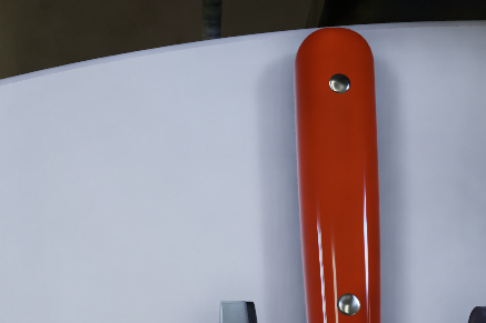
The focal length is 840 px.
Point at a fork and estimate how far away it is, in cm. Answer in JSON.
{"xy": [346, 265], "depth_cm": 17.6}
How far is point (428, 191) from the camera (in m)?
0.194
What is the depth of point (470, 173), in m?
0.195
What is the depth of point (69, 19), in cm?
103.5
